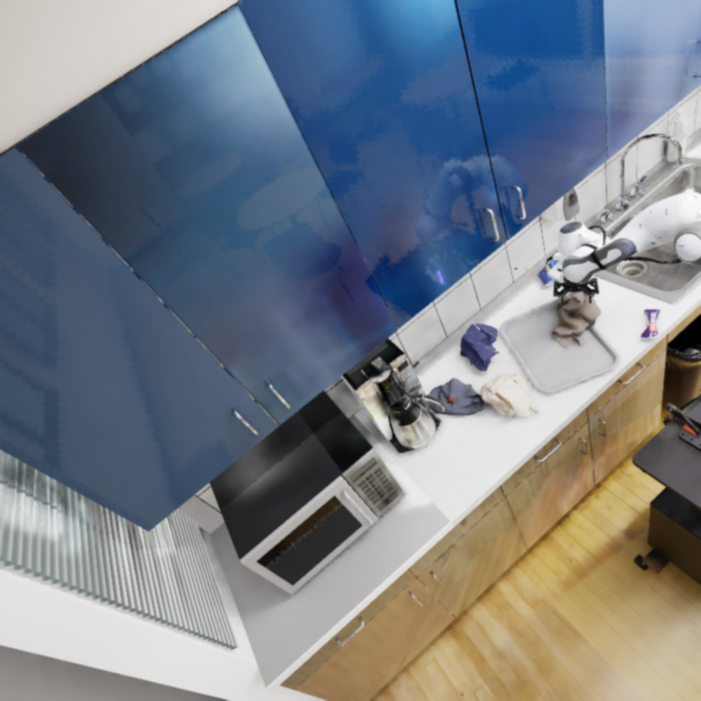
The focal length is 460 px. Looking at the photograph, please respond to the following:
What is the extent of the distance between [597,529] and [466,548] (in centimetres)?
76.8

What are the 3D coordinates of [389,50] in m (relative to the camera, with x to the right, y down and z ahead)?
(0.080, -0.620, 0.944)

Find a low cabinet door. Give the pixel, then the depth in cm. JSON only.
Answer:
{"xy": [458, 567], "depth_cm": 173.4}

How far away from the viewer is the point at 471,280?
1.922 meters

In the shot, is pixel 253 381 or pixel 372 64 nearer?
pixel 372 64

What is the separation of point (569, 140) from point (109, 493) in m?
1.552

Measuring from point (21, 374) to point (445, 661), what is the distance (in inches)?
77.81

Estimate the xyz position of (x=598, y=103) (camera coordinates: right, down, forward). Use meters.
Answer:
(0.710, -0.708, 1.309)

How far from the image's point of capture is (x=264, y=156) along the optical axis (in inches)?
36.05

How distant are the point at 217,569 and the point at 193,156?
4.697 ft

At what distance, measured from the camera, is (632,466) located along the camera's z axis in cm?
216.0

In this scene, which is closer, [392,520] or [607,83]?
[607,83]

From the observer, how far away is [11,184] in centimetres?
73.9

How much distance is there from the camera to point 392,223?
3.752 feet

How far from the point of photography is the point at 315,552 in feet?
4.804

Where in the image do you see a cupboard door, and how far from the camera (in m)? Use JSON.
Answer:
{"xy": [534, 59], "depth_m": 1.131}

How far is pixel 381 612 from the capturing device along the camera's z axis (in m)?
1.582

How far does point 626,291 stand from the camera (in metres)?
1.787

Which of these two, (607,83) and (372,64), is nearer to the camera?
(372,64)
